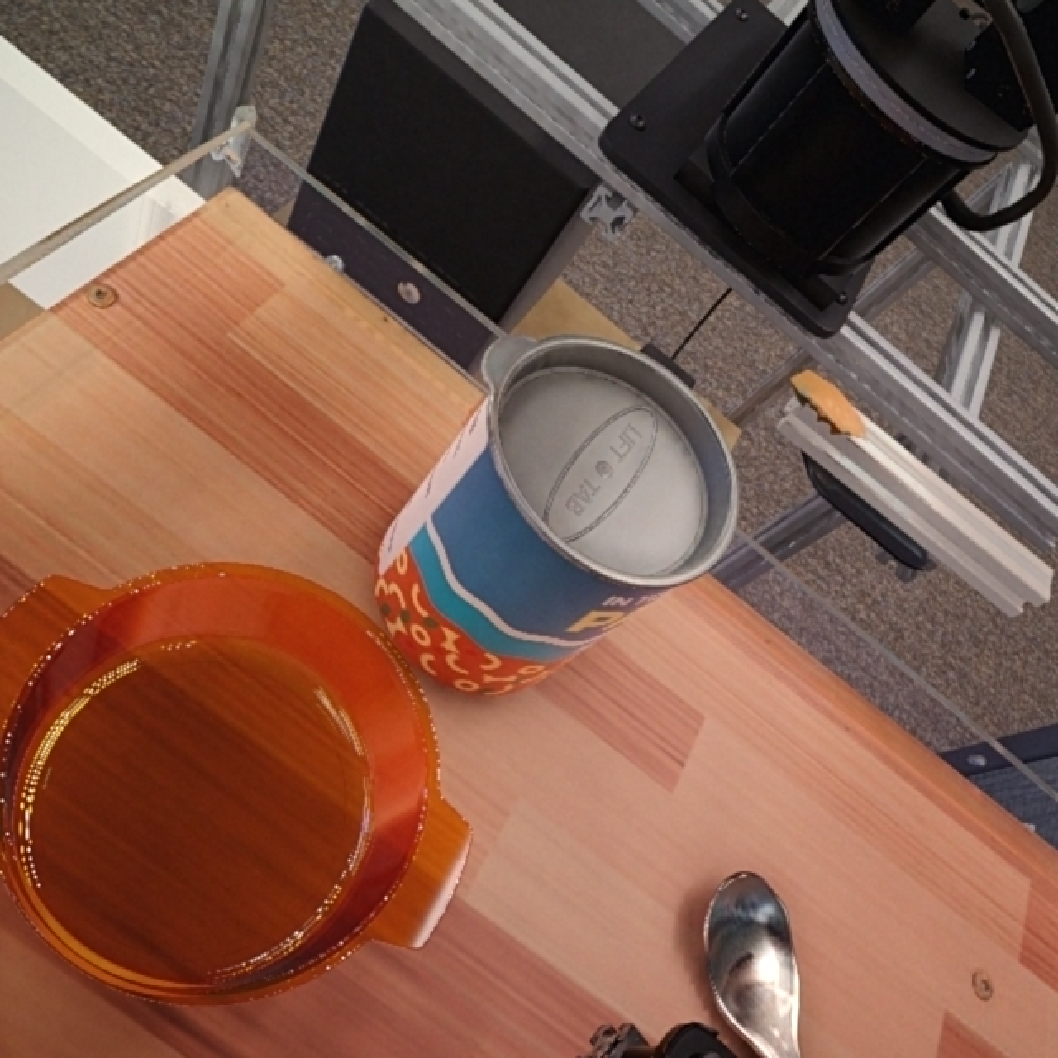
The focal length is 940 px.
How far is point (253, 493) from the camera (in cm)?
25.6
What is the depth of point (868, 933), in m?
0.283
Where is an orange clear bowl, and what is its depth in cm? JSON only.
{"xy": [281, 794], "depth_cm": 22.2}
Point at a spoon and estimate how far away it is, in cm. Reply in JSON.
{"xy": [749, 1002], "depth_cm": 25.2}
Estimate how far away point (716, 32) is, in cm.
47.6
